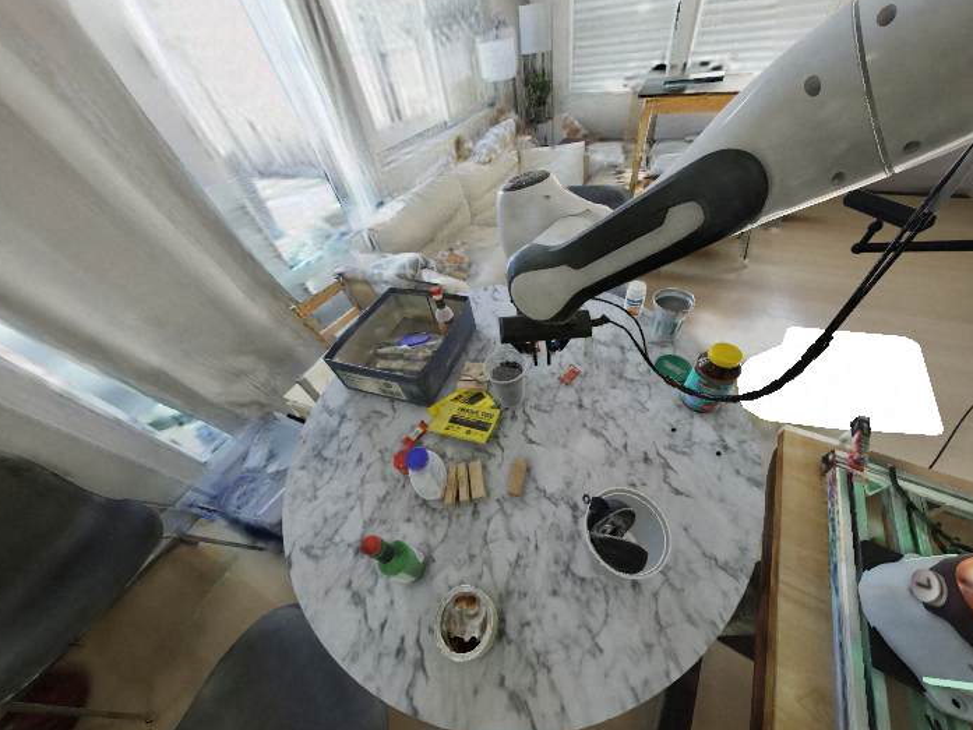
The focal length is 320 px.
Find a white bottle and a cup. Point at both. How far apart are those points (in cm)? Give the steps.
White bottle: at (426, 485), depth ~ 56.8 cm
Cup: at (507, 384), depth ~ 67.6 cm
Offset in the image plane ~ 22.5 cm
Depth offset = 67.6 - 56.8 = 10.8 cm
Total distance = sqrt(offset in the image plane**2 + depth offset**2) = sqrt(22.5**2 + 10.8**2) = 25.0 cm
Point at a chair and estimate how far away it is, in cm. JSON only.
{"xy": [73, 567], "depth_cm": 91.8}
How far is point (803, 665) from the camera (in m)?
0.454
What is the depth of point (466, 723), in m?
0.431
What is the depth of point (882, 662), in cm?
41.4
